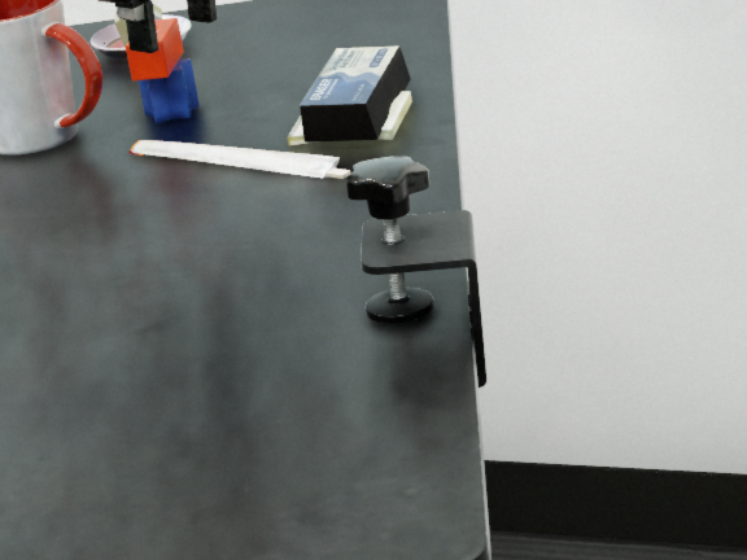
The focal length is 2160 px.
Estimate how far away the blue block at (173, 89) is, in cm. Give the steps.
True size ≈ 4.3 cm
Endpoints: (141, 96), (195, 86)
Apparent size = sqrt((195 - 141)^2 + (96 - 86)^2) = 55 px
Depth = focal length * true size / apparent size = 2160 * 4.3 / 55 = 168.9 cm
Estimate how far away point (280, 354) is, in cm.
127.6
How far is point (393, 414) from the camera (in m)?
1.184
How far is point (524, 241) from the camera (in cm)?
241.5
